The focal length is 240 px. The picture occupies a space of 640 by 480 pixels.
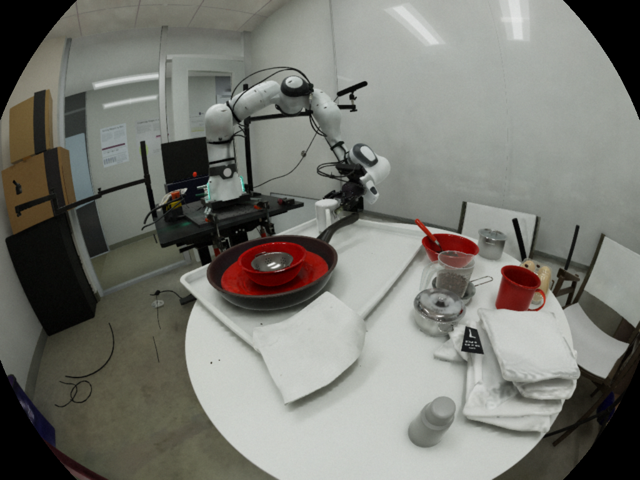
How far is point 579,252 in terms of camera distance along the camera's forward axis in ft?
2.290

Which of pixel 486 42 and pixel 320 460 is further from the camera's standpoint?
pixel 486 42

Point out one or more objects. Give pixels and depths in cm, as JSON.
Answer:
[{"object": "chair", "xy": [573, 312], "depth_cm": 58.6}, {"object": "dark frying pan", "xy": [230, 254], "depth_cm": 61.1}, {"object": "white towel", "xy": [300, 360], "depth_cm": 28.7}, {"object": "folded towels", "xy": [519, 345], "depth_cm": 21.1}, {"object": "small shaker", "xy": [425, 429], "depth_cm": 17.1}]

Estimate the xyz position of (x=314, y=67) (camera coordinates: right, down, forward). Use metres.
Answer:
(-0.044, -1.441, 1.597)

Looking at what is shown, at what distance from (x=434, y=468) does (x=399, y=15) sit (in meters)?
1.916

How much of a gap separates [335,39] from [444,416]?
208.6 centimetres

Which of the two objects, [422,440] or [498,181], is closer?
[422,440]

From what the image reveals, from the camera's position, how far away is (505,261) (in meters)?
0.551

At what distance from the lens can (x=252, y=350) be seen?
353 millimetres

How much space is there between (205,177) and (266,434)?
1375mm

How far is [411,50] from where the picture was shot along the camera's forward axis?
103.8cm

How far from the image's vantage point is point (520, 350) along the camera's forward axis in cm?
20.1

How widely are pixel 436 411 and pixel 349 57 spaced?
1.912 meters

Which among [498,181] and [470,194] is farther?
[470,194]

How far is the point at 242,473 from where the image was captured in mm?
545

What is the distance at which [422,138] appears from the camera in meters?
1.231

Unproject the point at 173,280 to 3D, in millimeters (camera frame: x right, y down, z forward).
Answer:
(-1424, 392, 1960)

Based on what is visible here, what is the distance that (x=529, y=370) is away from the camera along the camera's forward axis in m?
0.166
